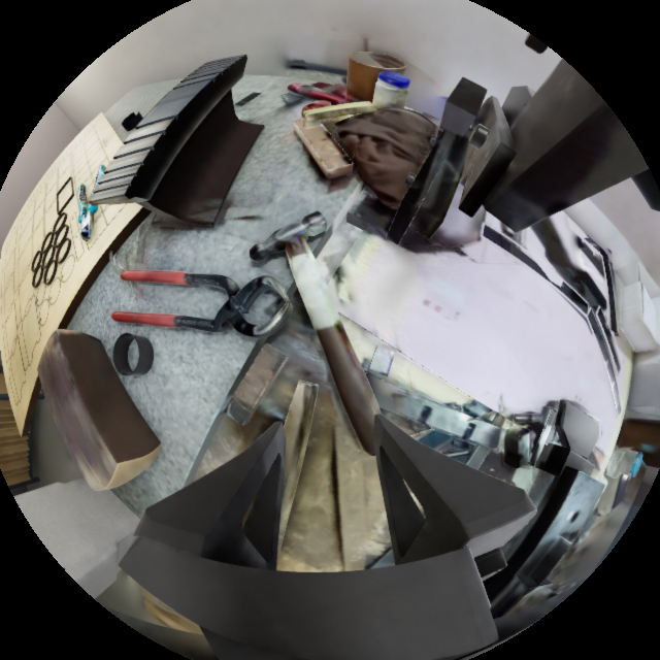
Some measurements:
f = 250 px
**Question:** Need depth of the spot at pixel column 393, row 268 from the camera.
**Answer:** roughly 24.1 cm

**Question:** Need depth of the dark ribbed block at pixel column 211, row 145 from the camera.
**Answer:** roughly 21.5 cm

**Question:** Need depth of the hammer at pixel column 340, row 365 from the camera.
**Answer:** roughly 20.1 cm

